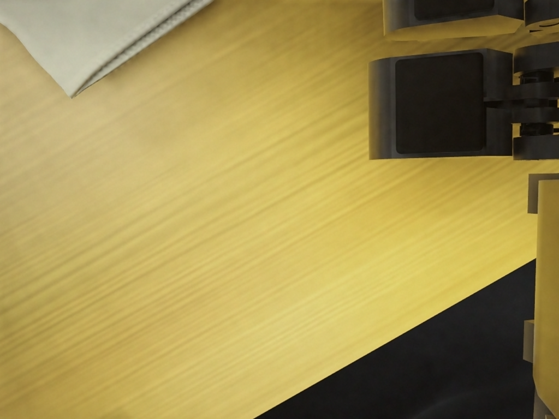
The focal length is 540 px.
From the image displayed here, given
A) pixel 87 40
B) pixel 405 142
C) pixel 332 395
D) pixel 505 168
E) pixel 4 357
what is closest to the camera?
pixel 405 142

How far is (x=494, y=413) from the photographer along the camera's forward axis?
2.358 ft

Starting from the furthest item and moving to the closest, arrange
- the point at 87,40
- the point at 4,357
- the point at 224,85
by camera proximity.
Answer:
the point at 4,357, the point at 224,85, the point at 87,40

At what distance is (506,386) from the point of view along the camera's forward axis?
78.6 centimetres

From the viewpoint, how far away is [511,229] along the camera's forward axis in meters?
0.279

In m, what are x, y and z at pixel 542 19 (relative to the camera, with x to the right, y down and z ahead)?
(0.054, -0.039, 0.112)

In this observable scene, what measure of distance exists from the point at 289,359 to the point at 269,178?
0.322 feet

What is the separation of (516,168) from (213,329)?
0.550ft

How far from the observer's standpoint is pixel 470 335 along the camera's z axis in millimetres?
933

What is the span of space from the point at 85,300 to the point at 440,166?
17.5 centimetres

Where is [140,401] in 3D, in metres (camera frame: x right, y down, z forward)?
(-0.069, 0.094, 0.267)

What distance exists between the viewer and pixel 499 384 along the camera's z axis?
31.87 inches

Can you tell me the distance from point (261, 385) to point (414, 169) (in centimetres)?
13.4

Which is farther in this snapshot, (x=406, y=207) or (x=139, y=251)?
(x=406, y=207)

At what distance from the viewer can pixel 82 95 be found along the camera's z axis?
213 millimetres

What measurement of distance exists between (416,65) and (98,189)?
15.4 centimetres

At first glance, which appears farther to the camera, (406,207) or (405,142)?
(406,207)

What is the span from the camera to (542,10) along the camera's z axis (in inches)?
4.40

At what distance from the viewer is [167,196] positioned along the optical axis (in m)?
0.234

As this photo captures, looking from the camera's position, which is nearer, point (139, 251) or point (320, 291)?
point (139, 251)

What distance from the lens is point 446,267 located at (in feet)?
0.913

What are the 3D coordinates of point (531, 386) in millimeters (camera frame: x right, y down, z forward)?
(340, 238, 729)

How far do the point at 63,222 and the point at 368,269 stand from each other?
0.471 ft
